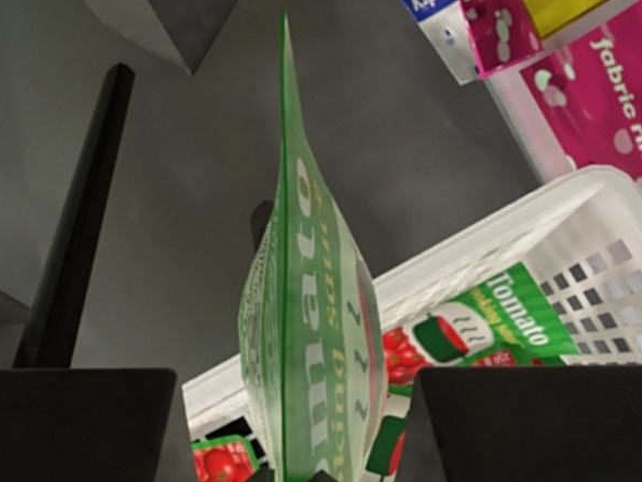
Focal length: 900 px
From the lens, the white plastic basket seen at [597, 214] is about 52 cm away.
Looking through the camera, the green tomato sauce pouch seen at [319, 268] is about 17 cm away.
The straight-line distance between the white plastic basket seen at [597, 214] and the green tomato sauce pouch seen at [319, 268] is 39 cm.
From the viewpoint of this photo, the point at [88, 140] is 109 cm away.
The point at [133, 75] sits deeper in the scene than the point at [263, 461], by 46 cm.
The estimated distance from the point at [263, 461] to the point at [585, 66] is 56 cm.
